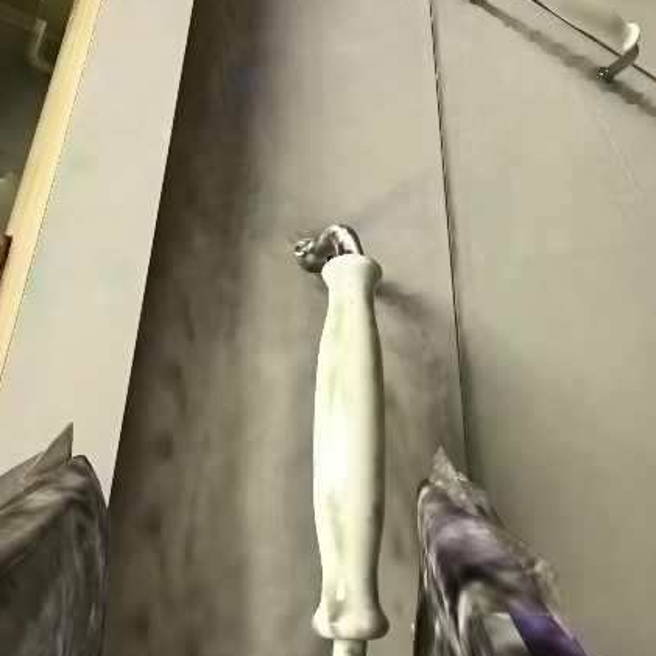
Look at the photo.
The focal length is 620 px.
### Does the surface at (220, 387) appear on the left or right relative to the tool tip?
left

### In which direction and by how much should the end effector translate sideways to align with the surface at (585, 95)? (in centimeters) Number only. Count right as positive.
17.3

### Is the gripper going to be short of the surface at (220, 387) even after moving 4 centimeters in the direction it points? Yes or no?
Yes

### For the fingers to point straight at the surface at (600, 108), how much horizontal and vertical travel is needed? (in centimeters) Number only. Positive means right and down.
18.5, -14.3

### Where is the surface at (220, 387) vertically relative to where my hand is pointing, in the wrist camera image? (in centimeters) Number only. Use signs: + is down.
-0.4

### would 40 centimeters of forward travel leave the gripper short of the surface at (585, 95)
Yes or no?
No

### Forward distance along the tool axis, fingertips to the surface at (600, 108)? (in centimeters) Number only.
31.9

